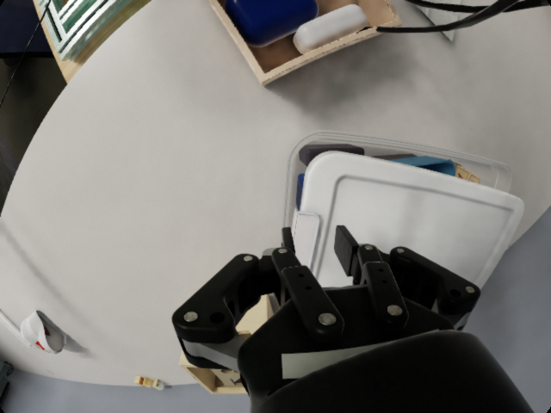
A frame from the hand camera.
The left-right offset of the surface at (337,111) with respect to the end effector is 5.1 centimetres right.
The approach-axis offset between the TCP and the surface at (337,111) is 13.2 centimetres.
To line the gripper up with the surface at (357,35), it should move 5.2 centimetres right and 17.7 centimetres up.
